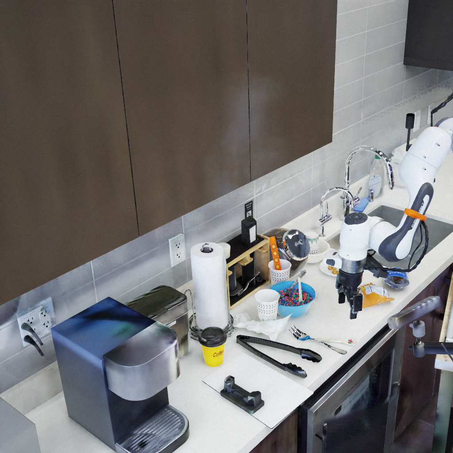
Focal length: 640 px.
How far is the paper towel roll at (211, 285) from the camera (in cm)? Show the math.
Actual size: about 11.0 cm
Opposite edges: (193, 287), (226, 284)
Apparent size = sqrt((226 - 193)^2 + (287 - 284)^2) = 33 px
Distance from the camera = focal length * actual size / apparent size = 640 * 11.0 / 33 = 213.3 cm
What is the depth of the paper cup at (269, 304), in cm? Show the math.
Actual size: about 7.4 cm
Opposite edges: (257, 305), (278, 304)
Apparent size = sqrt((278 - 257)^2 + (305 - 304)^2) = 21 px
Distance from the camera = focal length * actual size / apparent size = 640 * 7.4 / 21 = 225.5 cm
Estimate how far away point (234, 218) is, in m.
2.45
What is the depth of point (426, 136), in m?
1.90
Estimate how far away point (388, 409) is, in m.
2.44
